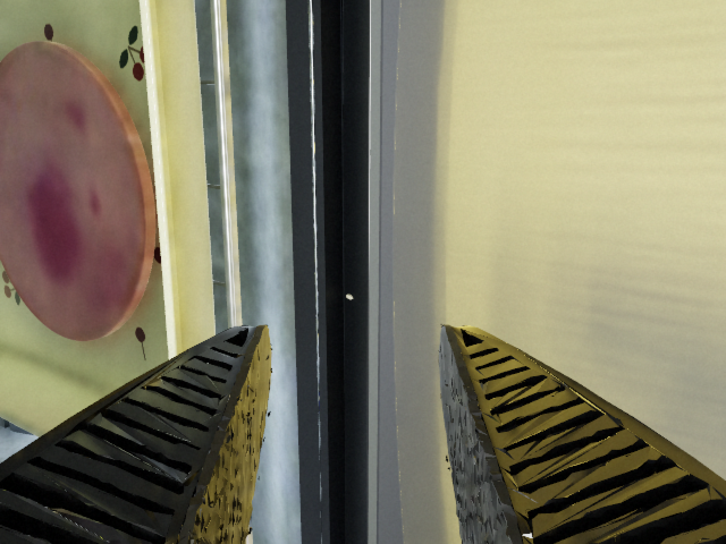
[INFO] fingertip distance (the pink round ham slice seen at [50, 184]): 13.6cm
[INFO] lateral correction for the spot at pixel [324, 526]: left: 1.0cm
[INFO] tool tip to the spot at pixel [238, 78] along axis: 11.2cm
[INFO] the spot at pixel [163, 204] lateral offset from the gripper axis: left: 4.2cm
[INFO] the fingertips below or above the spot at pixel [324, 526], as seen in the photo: above
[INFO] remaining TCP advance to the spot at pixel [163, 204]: 4.9cm
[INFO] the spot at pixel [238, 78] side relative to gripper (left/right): left
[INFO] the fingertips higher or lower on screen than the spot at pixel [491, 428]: higher
